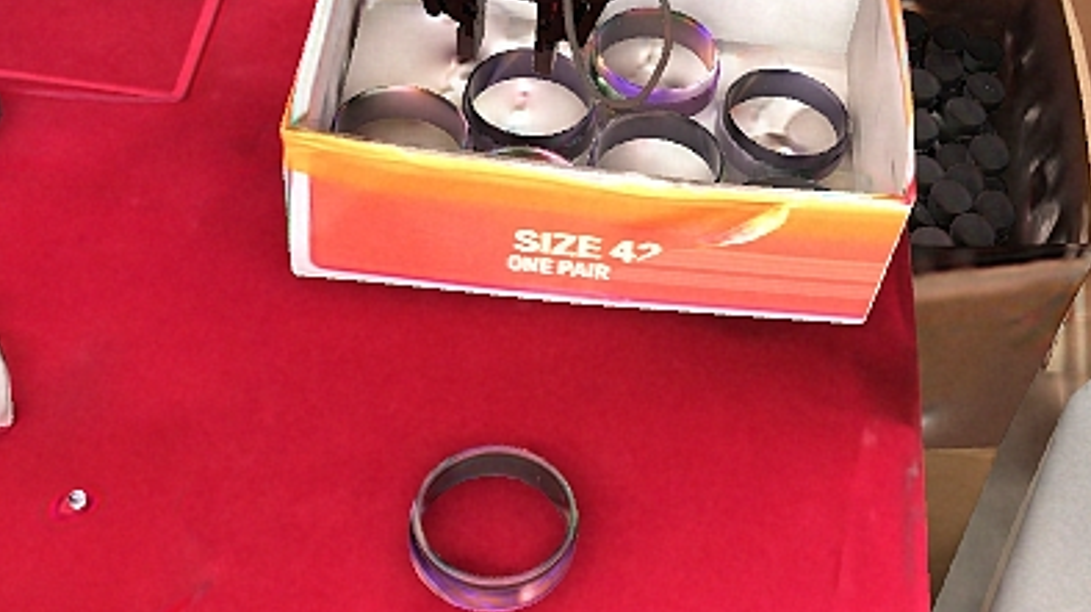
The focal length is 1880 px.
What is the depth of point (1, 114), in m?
0.96
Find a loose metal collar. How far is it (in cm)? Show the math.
Pixel: (458, 582)
Endpoints: (409, 528), (578, 528)
Apparent span = 578 - 409 = 169 px
Actual span: about 7.2 cm
Depth = focal length * actual span / apparent span = 1880 * 7.2 / 169 = 80.1 cm
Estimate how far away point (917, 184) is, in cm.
145.6
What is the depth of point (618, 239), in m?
0.90
